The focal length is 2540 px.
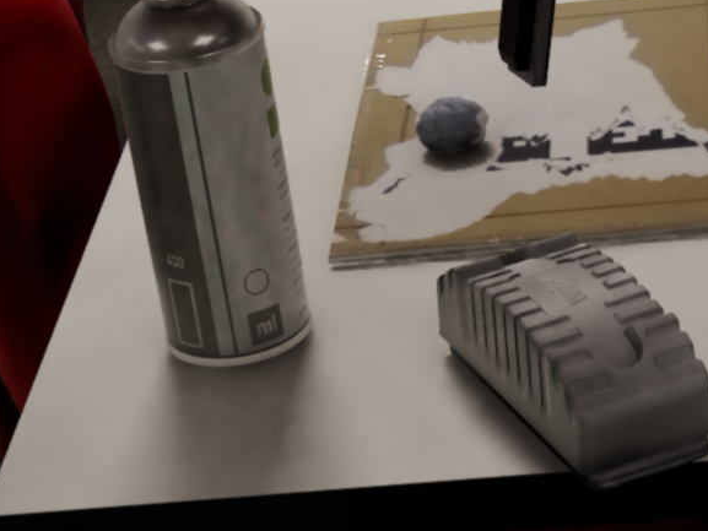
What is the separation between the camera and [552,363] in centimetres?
95.8

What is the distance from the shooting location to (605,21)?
1369mm

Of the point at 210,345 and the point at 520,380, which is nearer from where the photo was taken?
the point at 520,380

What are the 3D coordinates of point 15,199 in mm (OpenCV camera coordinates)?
(-225, -44, 1688)

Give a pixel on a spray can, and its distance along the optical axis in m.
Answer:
[231, 168], 1.049 m

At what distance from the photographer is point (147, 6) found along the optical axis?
104.1 centimetres

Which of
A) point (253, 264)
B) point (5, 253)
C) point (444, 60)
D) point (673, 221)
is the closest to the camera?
point (253, 264)

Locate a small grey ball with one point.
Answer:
(466,120)

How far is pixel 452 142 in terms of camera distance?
4.048 ft

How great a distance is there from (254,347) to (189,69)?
0.431ft

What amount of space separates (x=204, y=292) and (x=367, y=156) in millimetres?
205

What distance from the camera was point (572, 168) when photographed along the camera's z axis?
1.209 metres

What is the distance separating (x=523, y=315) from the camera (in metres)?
0.986

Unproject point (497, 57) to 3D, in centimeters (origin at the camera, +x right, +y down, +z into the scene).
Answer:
(7.6, -11.1, 134.6)

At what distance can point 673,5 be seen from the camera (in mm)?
1376

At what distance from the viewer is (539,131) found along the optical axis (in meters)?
1.253

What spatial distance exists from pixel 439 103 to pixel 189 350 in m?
0.222

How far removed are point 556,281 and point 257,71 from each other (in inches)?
6.01

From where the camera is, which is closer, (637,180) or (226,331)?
(226,331)

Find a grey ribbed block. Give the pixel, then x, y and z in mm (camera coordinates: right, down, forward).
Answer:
[563,367], at (79, 38, 957)
